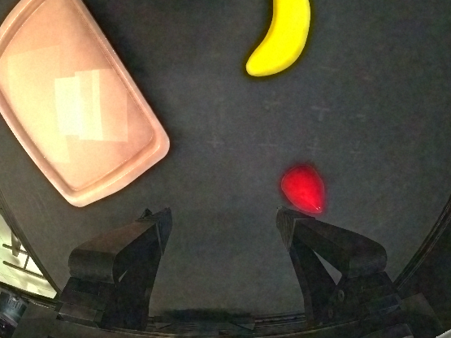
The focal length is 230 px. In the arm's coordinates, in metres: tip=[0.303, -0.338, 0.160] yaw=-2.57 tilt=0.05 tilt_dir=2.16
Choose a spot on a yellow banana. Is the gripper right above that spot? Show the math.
Yellow banana: pixel (288, 37)
Going straight down, the gripper lands at: (220, 156)
Gap right in the image ≈ 0.043 m
Gap up in the image ≈ 0.109 m
Image right, in the arm's axes = (cos(yaw), sin(yaw)) = (cos(-2.57), sin(-2.57)) = (-0.841, -0.541)
Image up, in the arm's axes = (-sin(yaw), cos(yaw)) = (0.541, -0.841)
Move = gap right · image right + gap up · image up = 0.043 · (-0.841, -0.541) + 0.109 · (0.541, -0.841) = (0.023, -0.115) m
New position = tip + move = (0.303, -0.338) + (0.023, -0.115) = (0.326, -0.453) m
Distance to move = √(0.023² + (-0.115)²) = 0.117 m
Lined up (within 0.02 m)? 0.117 ≥ 0.02, so no
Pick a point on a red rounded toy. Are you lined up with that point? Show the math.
Red rounded toy: pixel (301, 188)
Going straight down, the gripper lands at: (220, 156)
Gap right in the image ≈ 0.073 m
Gap up in the image ≈ -0.015 m
Image right, in the arm's axes = (cos(yaw), sin(yaw)) = (cos(-2.57), sin(-2.57)) = (-0.841, -0.541)
Image up, in the arm's axes = (-sin(yaw), cos(yaw)) = (0.541, -0.841)
Move = gap right · image right + gap up · image up = 0.073 · (-0.841, -0.541) + (-0.015) · (0.541, -0.841) = (-0.070, -0.027) m
New position = tip + move = (0.303, -0.338) + (-0.070, -0.027) = (0.233, -0.365) m
Distance to move = √((-0.070)² + (-0.027)²) = 0.075 m
Lined up (within 0.02 m)? 0.075 ≥ 0.02, so no
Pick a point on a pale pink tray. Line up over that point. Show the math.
Pale pink tray: pixel (26, 75)
Going straight down, the gripper lands at: (220, 156)
Gap right in the image ≈ -0.197 m
Gap up in the image ≈ 0.100 m
Image right, in the arm's axes = (cos(yaw), sin(yaw)) = (cos(-2.57), sin(-2.57)) = (-0.841, -0.541)
Image up, in the arm's axes = (-sin(yaw), cos(yaw)) = (0.541, -0.841)
Move = gap right · image right + gap up · image up = -0.197 · (-0.841, -0.541) + 0.100 · (0.541, -0.841) = (0.220, 0.022) m
New position = tip + move = (0.303, -0.338) + (0.220, 0.022) = (0.523, -0.316) m
Distance to move = √(0.220² + 0.022²) = 0.221 m
Lined up already (within 0.02 m)? 0.221 ≥ 0.02, so no
